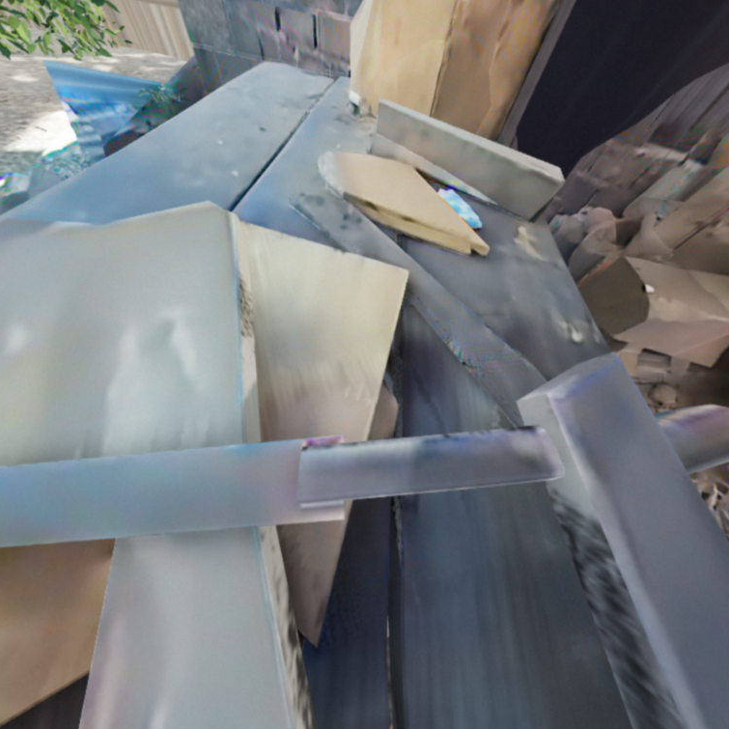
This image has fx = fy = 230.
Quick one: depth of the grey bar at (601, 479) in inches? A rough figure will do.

2 in.

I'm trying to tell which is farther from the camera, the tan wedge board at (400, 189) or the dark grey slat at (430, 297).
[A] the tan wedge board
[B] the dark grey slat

[A]

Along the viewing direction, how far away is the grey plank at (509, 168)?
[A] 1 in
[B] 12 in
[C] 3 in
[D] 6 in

[B]

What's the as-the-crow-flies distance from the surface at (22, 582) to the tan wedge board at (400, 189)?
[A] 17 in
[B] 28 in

[A]

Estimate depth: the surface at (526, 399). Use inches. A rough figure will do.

3 in.

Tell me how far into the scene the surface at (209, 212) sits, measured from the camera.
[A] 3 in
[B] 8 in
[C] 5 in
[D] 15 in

[C]

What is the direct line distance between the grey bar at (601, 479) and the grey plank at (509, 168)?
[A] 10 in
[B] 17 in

[B]

